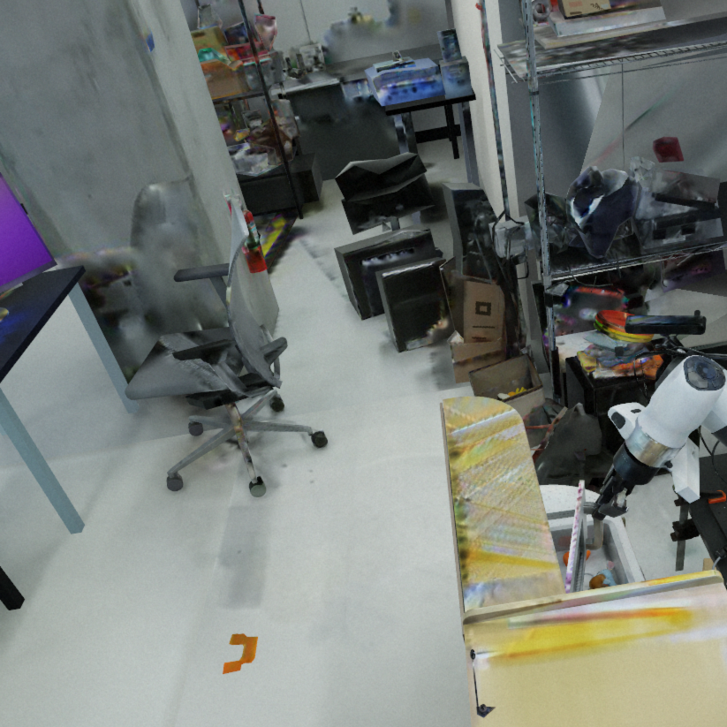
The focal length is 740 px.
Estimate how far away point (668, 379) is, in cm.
114.4
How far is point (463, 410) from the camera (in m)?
1.569
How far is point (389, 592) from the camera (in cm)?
253.0
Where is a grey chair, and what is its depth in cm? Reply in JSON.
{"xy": [234, 344], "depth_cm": 264.9}
